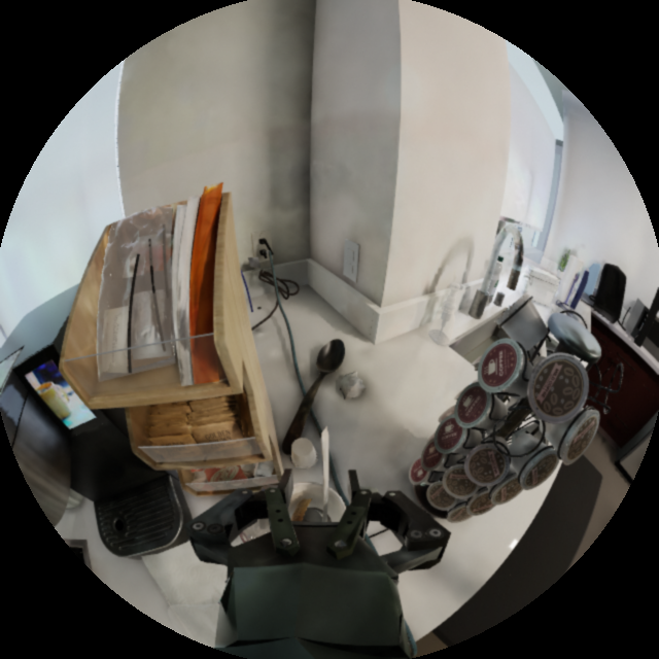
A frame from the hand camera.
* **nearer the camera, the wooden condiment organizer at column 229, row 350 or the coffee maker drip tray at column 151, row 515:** The wooden condiment organizer.
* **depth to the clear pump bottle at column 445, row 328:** 605mm.
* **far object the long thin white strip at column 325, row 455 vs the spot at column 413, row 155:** The spot at column 413, row 155.
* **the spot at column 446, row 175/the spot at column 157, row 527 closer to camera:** The spot at column 157, row 527.
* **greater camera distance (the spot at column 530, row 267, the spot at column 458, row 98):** The spot at column 530, row 267.
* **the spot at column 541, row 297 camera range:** 913mm.
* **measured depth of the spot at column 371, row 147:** 428mm.
